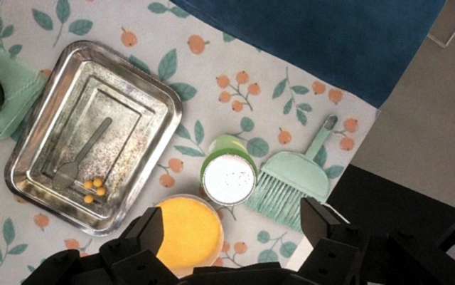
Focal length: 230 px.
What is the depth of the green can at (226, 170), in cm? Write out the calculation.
Actual size ≈ 5.4 cm
Edge pixels: (203, 162), (257, 181)
Size in pixels = sqrt((257 - 203)^2 + (181 - 162)^2) = 57 px
Distance from the camera = focal length * actual size / size in pixels = 230 * 5.4 / 57 = 21.8 cm
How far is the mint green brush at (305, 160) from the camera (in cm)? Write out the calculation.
Actual size ≈ 18.6 cm
Edge pixels: (274, 220), (330, 114)
Size in pixels = sqrt((330 - 274)^2 + (220 - 114)^2) = 120 px
Distance from the camera = focal length * actual size / size in pixels = 230 * 18.6 / 120 = 35.6 cm
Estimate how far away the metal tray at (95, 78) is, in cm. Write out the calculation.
Actual size ≈ 25.5 cm
Edge pixels: (54, 215), (132, 64)
Size in pixels = sqrt((132 - 54)^2 + (215 - 64)^2) = 170 px
Distance from the camera = focal length * actual size / size in pixels = 230 * 25.5 / 170 = 34.5 cm
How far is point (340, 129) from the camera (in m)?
0.361
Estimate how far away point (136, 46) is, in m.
0.340
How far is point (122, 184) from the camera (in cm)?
36.4
